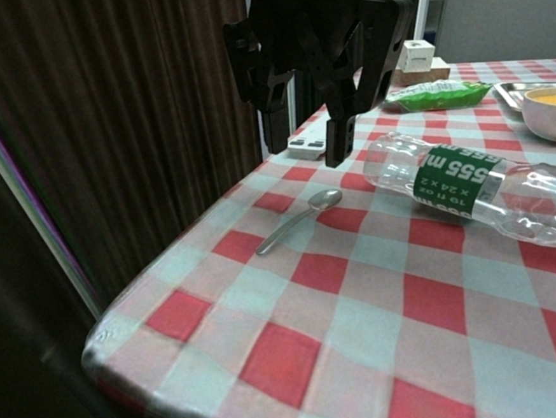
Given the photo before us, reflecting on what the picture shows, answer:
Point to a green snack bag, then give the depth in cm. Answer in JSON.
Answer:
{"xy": [421, 98], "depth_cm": 54.0}

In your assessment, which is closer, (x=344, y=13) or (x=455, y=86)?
(x=344, y=13)

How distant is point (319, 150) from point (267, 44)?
21.4cm

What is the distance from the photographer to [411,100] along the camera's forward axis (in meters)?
0.542

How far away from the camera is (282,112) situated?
24.2cm

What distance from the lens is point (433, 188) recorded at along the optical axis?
0.855ft

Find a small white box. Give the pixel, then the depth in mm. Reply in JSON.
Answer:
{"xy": [414, 56], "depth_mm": 684}

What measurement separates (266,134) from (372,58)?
0.105 metres

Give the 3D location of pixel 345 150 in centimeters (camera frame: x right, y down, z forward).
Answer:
(5.0, -4.4, 21.0)

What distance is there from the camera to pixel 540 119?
383 millimetres

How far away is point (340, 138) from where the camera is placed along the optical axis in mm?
206

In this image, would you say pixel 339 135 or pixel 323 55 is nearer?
pixel 323 55

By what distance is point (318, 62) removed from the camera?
0.178 m

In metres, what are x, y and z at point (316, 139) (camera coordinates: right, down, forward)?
(0.058, -0.107, 0.429)

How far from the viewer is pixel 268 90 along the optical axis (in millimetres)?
218

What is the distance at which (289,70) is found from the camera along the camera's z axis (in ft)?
0.659

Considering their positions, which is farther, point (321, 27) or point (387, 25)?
point (321, 27)

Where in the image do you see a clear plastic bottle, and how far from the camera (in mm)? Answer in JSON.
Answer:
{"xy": [476, 188], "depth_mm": 237}

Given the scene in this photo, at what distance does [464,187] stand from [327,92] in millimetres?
146

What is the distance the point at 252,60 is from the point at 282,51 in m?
0.044
